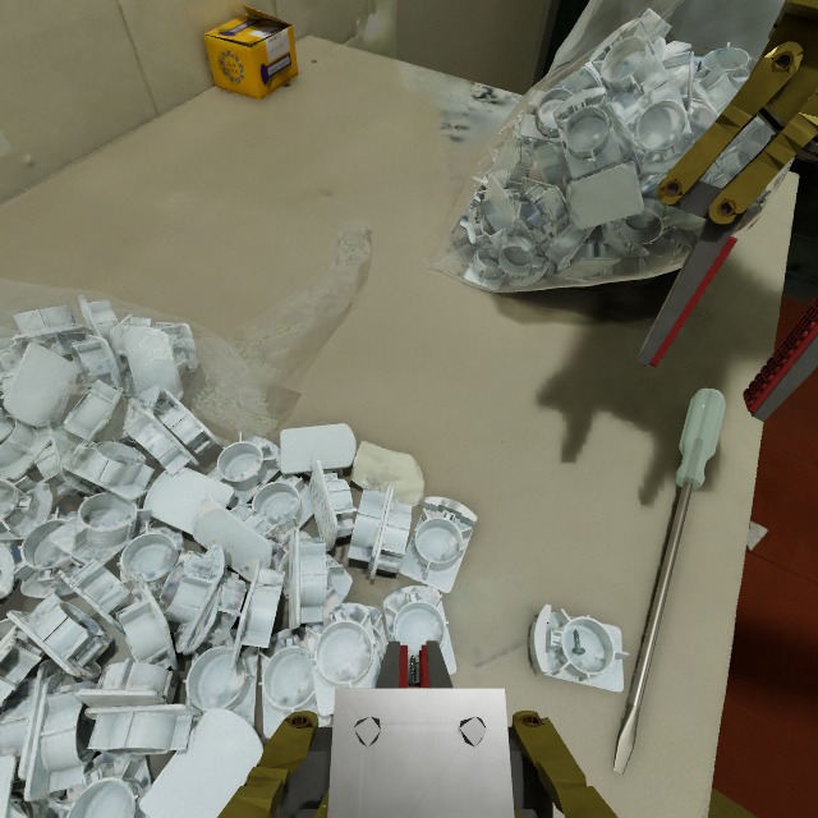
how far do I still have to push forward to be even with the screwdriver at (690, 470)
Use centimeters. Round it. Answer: 8 cm.
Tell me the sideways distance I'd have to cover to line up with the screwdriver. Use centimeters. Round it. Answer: 16 cm to the right.
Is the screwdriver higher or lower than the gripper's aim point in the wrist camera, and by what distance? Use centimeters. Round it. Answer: 7 cm up.
